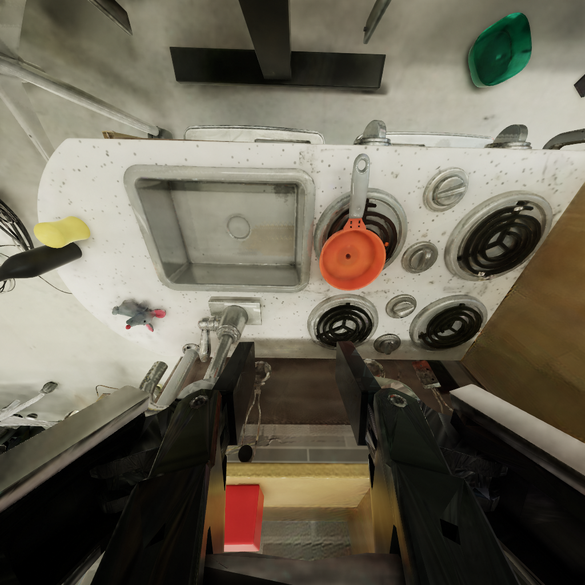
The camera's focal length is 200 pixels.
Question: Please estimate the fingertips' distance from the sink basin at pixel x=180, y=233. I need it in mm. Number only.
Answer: 359

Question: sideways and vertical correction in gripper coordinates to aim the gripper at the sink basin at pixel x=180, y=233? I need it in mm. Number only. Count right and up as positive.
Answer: -204, 83

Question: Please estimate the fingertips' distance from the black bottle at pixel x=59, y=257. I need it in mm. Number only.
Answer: 385

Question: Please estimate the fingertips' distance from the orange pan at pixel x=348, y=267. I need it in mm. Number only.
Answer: 228

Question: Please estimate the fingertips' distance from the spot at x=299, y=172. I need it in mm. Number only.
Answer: 241

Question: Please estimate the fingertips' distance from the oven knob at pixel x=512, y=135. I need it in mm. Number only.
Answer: 422

